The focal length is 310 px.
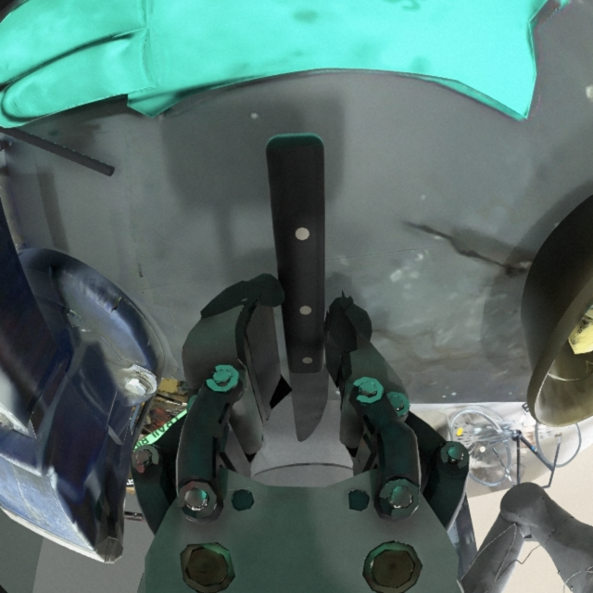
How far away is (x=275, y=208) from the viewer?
0.089 metres

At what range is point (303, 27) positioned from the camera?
0.074m

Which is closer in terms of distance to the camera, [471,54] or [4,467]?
[471,54]

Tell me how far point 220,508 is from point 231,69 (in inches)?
4.96

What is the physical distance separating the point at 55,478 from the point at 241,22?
224mm

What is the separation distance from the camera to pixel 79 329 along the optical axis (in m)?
0.148

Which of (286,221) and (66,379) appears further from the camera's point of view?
(66,379)

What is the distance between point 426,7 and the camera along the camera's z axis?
6.6 cm

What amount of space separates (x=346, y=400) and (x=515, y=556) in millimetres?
632

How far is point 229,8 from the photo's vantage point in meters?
0.065

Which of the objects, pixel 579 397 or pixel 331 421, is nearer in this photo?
pixel 579 397

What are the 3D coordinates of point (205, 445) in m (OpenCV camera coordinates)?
(-0.021, 0.034, 0.062)

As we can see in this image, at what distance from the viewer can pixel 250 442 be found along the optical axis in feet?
0.313

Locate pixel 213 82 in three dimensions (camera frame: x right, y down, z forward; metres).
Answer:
(-0.028, -0.073, 0.085)

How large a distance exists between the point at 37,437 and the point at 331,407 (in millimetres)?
476

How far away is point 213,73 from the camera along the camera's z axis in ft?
0.270

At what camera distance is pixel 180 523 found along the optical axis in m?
0.052
